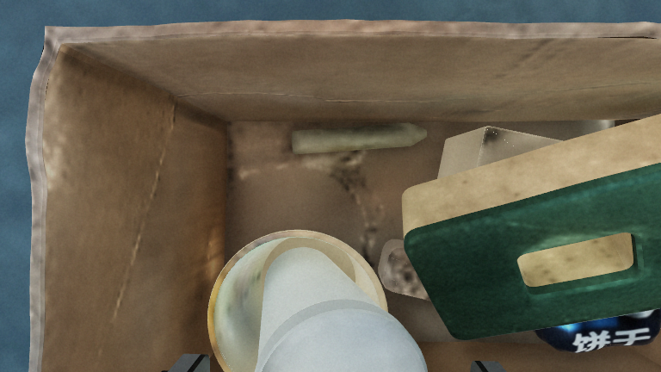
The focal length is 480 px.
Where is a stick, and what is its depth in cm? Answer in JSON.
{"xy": [342, 141], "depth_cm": 25.1}
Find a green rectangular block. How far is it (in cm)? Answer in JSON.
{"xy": [498, 223], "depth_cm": 16.3}
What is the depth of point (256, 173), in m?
0.265
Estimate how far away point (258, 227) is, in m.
0.266
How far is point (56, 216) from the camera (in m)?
0.121
